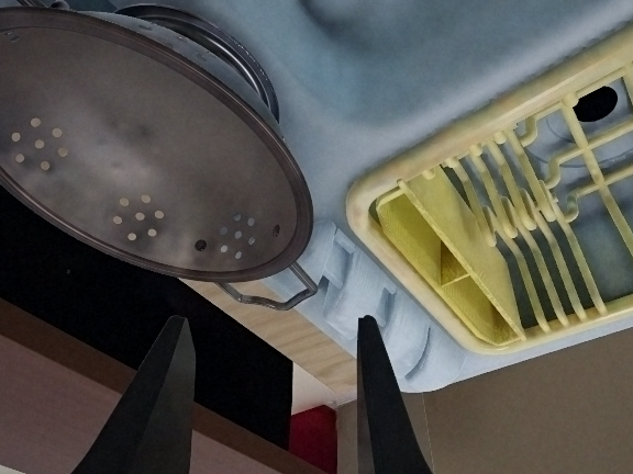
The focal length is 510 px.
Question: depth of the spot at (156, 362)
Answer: 8.4 cm

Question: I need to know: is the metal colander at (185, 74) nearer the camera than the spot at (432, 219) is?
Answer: Yes

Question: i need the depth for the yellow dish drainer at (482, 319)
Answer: 24.2 cm

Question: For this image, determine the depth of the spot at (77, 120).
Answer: 16.3 cm

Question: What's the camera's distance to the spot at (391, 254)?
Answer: 19.9 cm

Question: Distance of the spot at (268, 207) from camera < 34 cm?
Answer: Yes

